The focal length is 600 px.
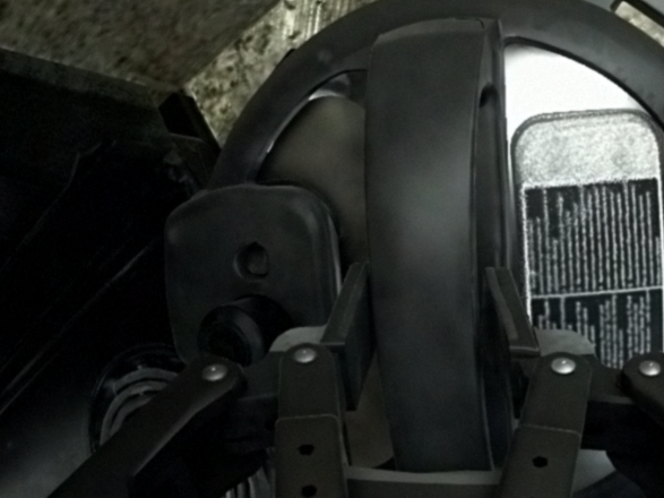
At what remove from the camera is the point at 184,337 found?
233 millimetres

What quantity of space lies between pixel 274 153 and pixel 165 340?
30.4cm

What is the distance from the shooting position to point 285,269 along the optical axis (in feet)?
0.665

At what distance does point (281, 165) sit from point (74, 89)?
0.238 meters

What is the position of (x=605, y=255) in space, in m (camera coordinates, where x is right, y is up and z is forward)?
(0.086, -0.003, 0.175)

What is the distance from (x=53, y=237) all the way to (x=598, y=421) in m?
0.448

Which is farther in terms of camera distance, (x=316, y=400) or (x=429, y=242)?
(x=429, y=242)

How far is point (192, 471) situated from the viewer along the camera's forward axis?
0.416ft

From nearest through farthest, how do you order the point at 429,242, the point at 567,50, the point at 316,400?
the point at 316,400, the point at 429,242, the point at 567,50

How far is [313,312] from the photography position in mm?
200

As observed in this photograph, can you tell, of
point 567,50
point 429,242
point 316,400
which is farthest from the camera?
point 567,50

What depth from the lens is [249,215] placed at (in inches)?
8.20

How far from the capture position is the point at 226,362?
4.95 inches

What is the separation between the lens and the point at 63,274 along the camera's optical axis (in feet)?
1.657

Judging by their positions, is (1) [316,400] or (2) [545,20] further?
(2) [545,20]

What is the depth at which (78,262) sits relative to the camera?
497 mm

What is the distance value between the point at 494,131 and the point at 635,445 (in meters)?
0.102

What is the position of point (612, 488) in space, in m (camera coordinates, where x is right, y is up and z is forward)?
(0.094, -0.087, 0.182)

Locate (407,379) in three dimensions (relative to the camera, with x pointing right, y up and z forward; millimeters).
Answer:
(19, -33, 148)

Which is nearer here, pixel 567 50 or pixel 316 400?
pixel 316 400

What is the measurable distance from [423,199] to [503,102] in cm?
5.9

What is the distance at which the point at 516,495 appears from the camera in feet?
0.273

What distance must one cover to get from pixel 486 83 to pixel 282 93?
81 mm
